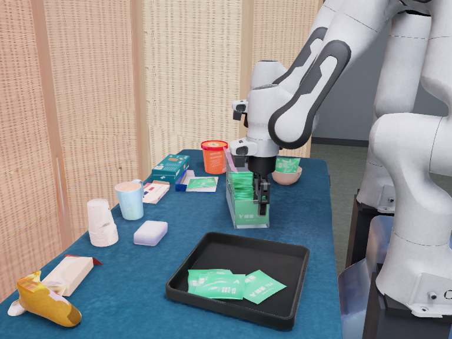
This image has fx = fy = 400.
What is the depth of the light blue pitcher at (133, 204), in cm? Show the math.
Physical span ≈ 12.2 cm
Edge pixels: (127, 181), (137, 219)
Apparent span = √((137 − 127)² + (219 − 181)²) = 39 px
Depth = focal length × physical span / apparent span = 400 × 12.2 / 39 = 125.1 cm
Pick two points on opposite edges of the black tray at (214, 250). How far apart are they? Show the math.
Physical span ≈ 28.5 cm
Edge pixels: (182, 262), (302, 289)
Apparent span = √((302 − 182)² + (289 − 262)²) = 123 px
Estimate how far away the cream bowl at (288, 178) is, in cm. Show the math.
Physical span ≈ 10.4 cm
Edge pixels: (273, 179), (301, 173)
Apparent span = √((301 − 273)² + (179 − 173)²) = 29 px
Depth = focal length × physical span / apparent span = 400 × 10.4 / 29 = 143.4 cm
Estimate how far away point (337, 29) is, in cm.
86.1
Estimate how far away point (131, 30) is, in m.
1.99
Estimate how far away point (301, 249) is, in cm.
102.0
